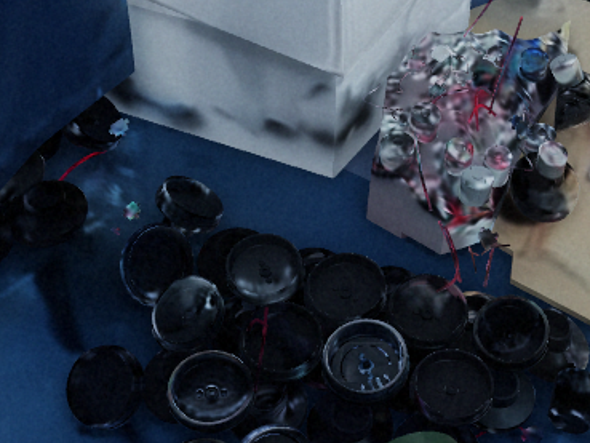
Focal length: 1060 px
What is the Euclidean distance between the point at (183,386) and the black cylinder at (571,403)? No need to be exact.
27 cm.
i need the depth for the point at (183,386)
No need to be exact.
75 cm.
If I'm looking through this camera, how far away is the piled housing at (202,405)? No need to be exact.
74 cm.
How far away from the viewer does the black cylinder at (571,403) sit? No need to be exact.
73 cm.
